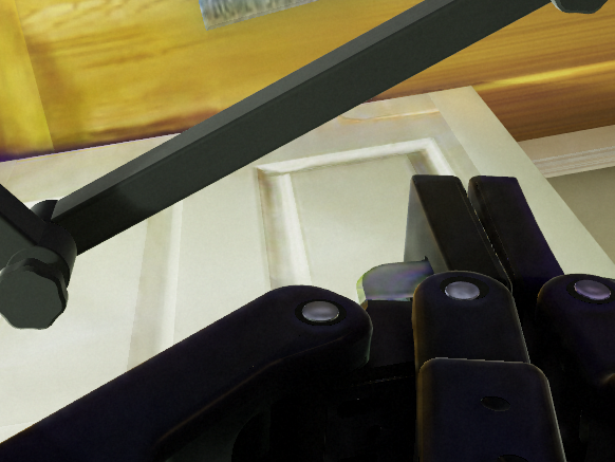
Which one's nearer, the spot at pixel (x=188, y=210) or the spot at pixel (x=290, y=324)? Answer in a sentence.
Between the spot at pixel (x=188, y=210) and the spot at pixel (x=290, y=324), the lens is nearest to the spot at pixel (x=290, y=324).
Depth of the spot at pixel (x=112, y=233) from the viewer? A rough figure will do. Answer in a sentence.
From the lens, the spot at pixel (x=112, y=233) is about 0.5 m away.
Depth comparison between the spot at pixel (x=436, y=96) and the spot at pixel (x=503, y=162): which is farther? Answer in a sentence.
Of the spot at pixel (x=436, y=96) and the spot at pixel (x=503, y=162), the more remote from the camera is the spot at pixel (x=436, y=96).
The spot at pixel (x=297, y=264) — depth? A rough figure will do. Answer in a sentence.
The estimated depth of the spot at pixel (x=297, y=264) from the camera is 1.2 m.
Looking at this photo, what's the depth of the spot at pixel (x=233, y=232)? A rough figure will do. Answer in a sentence.
The camera is separated from the spot at pixel (x=233, y=232) by 1.3 m.
Please give distance of the spot at pixel (x=112, y=233) from the spot at pixel (x=503, y=162). A rough figure will do. Answer in a sentence.
The distance of the spot at pixel (x=112, y=233) from the spot at pixel (x=503, y=162) is about 1.0 m.
